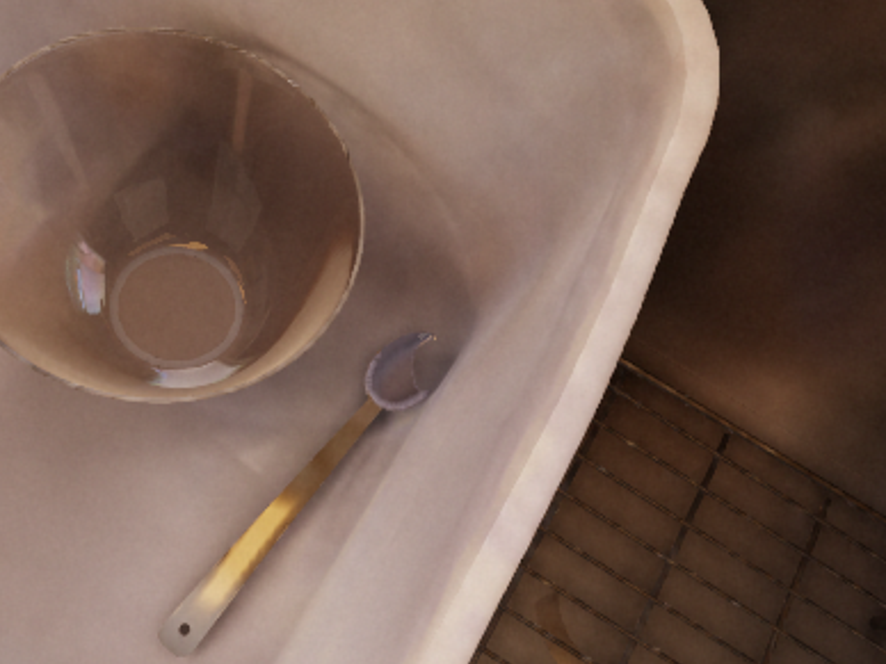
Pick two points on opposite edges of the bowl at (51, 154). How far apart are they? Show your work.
Actual size ≈ 16.3 cm
Edges: (150, 27), (150, 403)
Size in the image = 403 - 27 = 376 px
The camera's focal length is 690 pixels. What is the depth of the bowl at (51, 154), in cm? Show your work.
Depth = focal length × actual size / size in the image = 690 × 16.3 / 376 = 29.9 cm
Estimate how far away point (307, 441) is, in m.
0.357
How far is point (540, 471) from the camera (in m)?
0.172
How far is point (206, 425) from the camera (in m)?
0.351
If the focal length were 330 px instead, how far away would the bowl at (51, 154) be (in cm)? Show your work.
Depth = focal length × actual size / size in the image = 330 × 16.3 / 376 = 14.3 cm
